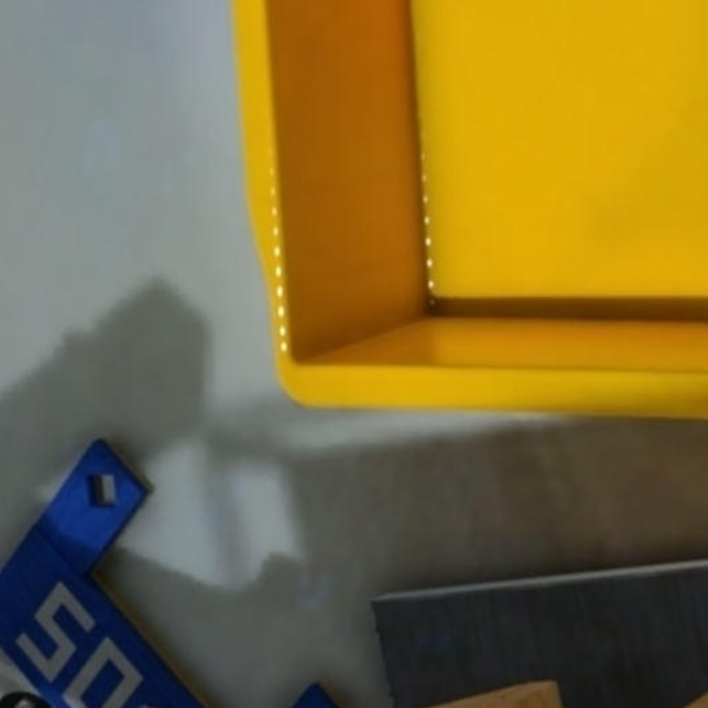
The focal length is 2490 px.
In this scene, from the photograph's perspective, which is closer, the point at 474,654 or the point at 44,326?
the point at 474,654

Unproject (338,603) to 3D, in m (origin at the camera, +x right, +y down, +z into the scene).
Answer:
(-0.005, 0.075, 0.746)

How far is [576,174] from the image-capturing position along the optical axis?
67.3 centimetres

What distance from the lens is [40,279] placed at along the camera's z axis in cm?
78.9

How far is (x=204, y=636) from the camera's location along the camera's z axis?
0.776 metres

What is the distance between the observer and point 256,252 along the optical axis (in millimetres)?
741

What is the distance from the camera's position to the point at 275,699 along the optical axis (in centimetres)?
76.5

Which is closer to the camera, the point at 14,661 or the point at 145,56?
the point at 145,56

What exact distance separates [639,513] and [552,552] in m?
0.031

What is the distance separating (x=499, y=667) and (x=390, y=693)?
0.039 metres

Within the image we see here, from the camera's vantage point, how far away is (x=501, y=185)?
0.686m

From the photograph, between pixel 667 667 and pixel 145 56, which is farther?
pixel 145 56

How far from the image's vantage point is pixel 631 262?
0.668 metres

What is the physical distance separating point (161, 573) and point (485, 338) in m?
0.170

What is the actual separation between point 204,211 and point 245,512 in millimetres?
93

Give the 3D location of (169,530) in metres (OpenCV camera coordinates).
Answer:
(-0.058, 0.055, 0.777)

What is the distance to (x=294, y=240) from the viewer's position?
2.136 feet

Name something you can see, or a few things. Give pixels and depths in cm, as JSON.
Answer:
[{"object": "sign", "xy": [110, 665], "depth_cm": 78.8}]
